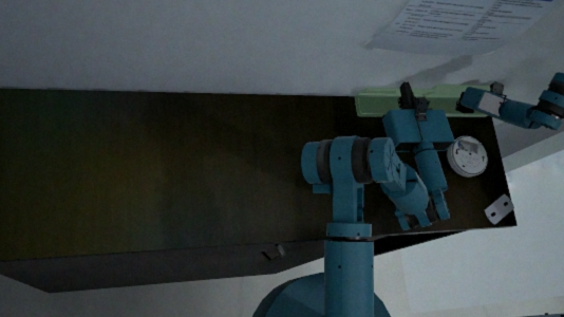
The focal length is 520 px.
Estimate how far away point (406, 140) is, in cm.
111.4
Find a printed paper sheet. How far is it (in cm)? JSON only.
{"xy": [472, 31], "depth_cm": 100.1}
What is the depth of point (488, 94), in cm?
114.0
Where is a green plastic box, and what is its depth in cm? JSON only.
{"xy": [365, 104], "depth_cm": 127.3}
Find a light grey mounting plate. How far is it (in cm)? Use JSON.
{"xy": [495, 206], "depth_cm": 128.2}
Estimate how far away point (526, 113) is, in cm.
104.4
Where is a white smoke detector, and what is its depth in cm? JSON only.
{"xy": [474, 164], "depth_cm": 126.4}
